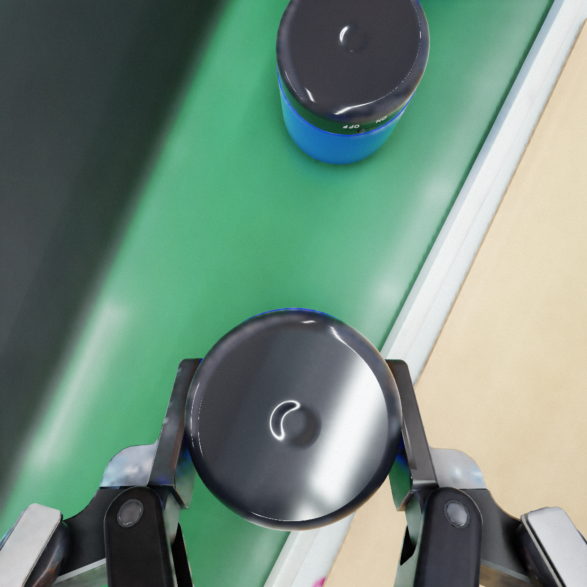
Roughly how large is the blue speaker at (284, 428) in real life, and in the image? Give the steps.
Actual span ≈ 5.6 cm
Edges: (215, 498), (370, 342)
Span in the image = √((370 - 215)² + (498 - 342)²) = 220 px
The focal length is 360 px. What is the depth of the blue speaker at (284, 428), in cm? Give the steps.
Distance from the camera = focal length × actual span / span in the image = 360 × 5.6 / 220 = 9.2 cm
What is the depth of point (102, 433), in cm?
20.0
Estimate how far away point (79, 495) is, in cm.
20.2
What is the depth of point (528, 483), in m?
0.18
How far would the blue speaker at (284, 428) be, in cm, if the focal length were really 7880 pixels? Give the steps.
Distance from the camera = focal length × actual span / span in the image = 7880 × 5.6 / 220 = 200.6 cm
